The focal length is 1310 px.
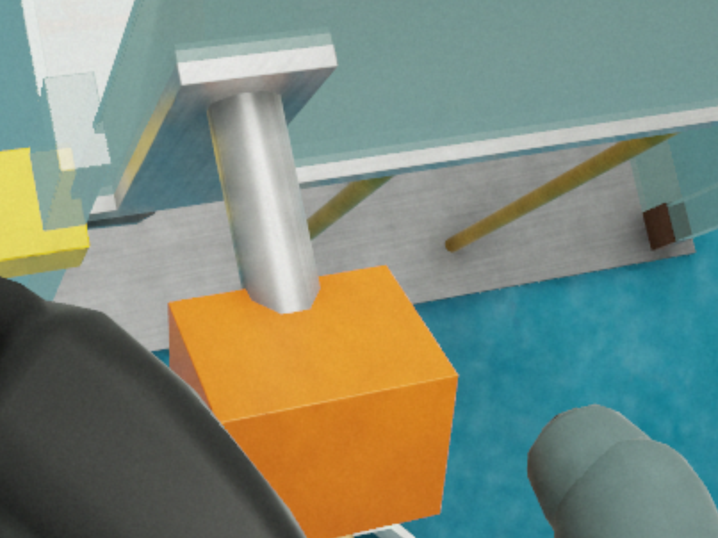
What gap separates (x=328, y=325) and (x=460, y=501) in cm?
33.3

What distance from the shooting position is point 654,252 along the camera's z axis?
1.754 ft

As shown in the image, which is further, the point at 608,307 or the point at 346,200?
the point at 608,307

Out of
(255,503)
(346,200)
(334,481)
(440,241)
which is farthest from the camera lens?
(440,241)

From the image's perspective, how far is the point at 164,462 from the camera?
0.079 m

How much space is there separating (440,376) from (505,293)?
35.2 centimetres

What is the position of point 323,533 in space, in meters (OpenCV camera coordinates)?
(-0.005, 0.036, 0.176)

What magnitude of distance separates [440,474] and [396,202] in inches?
13.08

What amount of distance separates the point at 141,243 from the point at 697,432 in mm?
233

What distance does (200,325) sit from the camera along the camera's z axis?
17.3 centimetres

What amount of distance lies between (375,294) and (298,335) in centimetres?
1.4

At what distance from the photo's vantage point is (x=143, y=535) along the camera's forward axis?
0.252ft

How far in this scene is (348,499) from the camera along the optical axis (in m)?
0.174

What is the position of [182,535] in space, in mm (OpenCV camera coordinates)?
(-10, 16, 77)

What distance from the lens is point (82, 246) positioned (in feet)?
0.777

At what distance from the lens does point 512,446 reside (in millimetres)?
506

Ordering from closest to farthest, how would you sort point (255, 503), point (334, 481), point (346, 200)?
point (255, 503)
point (334, 481)
point (346, 200)

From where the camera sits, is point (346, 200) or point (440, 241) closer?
point (346, 200)

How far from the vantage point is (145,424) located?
8.1 cm

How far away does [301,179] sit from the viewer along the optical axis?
0.252 metres

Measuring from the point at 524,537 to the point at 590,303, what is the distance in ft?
0.315

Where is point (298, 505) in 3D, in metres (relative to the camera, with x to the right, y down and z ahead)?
(-0.008, 0.031, 0.171)

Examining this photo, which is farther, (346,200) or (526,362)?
(526,362)
